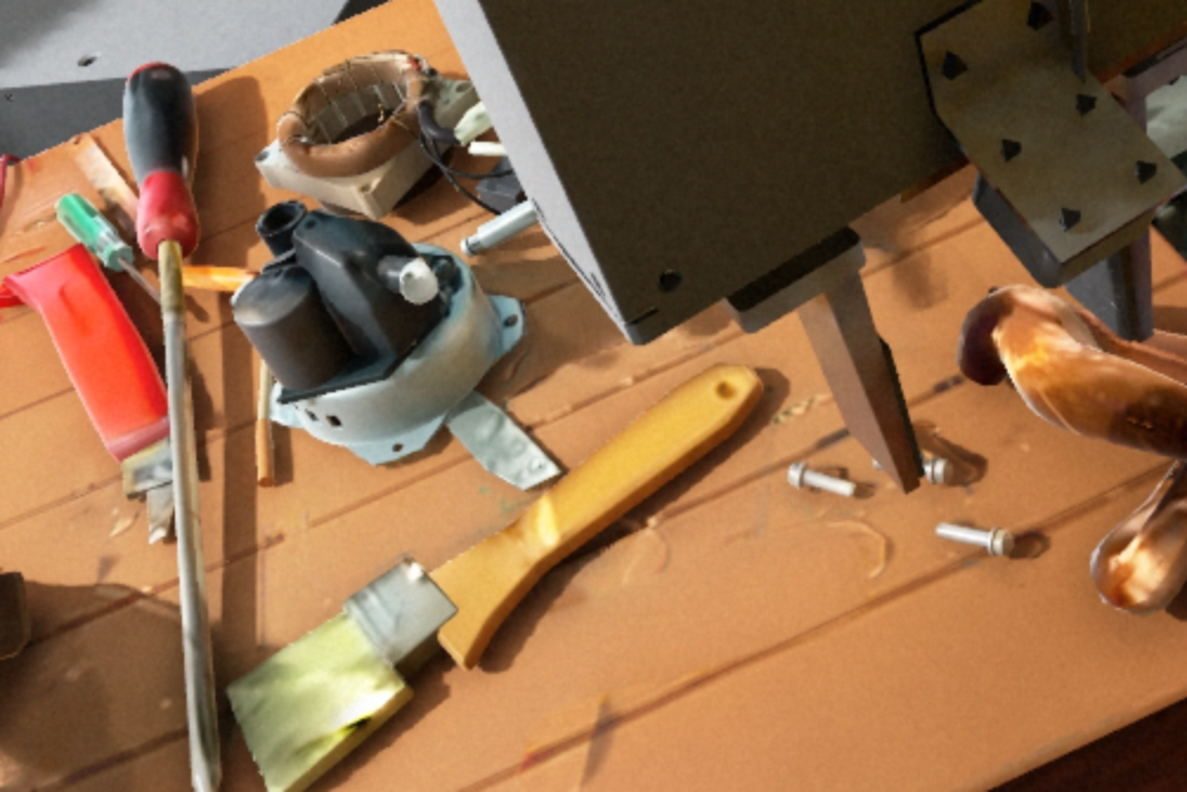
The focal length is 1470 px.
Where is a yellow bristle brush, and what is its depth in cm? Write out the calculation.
Position in the image: (339, 698)
Edges: (248, 751), (758, 378)
Span in pixels = √((758 - 248)² + (751 - 378)²) = 632 px
Actual span ≈ 17.4 cm
Distance from the camera = focal length · actual span / span in pixels = 1470 · 17.4 / 632 = 40.5 cm
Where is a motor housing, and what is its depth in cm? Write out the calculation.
Position in the image: (336, 327)
Edges: (241, 285), (475, 385)
Span in pixels = √((475 - 241)² + (385 - 285)²) = 254 px
Actual span ≈ 8.0 cm
Distance from the camera = focal length · actual span / span in pixels = 1470 · 8.0 / 254 = 46.3 cm
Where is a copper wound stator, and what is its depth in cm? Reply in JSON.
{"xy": [348, 119], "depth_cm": 59.5}
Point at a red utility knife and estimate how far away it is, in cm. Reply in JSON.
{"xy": [102, 377], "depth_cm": 51.9}
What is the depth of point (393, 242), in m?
0.458
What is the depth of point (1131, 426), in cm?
35.7
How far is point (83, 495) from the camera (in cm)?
49.4
